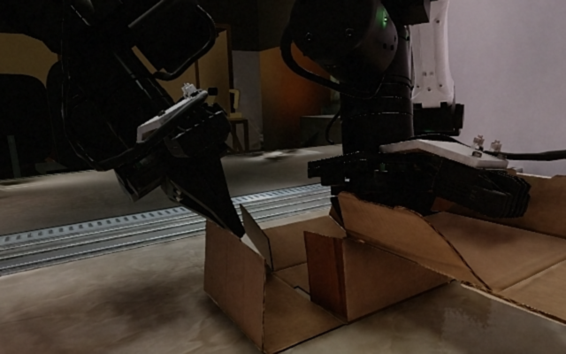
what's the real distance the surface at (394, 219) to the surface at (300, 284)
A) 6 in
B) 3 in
A

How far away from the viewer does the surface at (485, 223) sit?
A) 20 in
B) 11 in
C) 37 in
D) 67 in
B

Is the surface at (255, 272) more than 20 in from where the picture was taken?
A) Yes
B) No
B

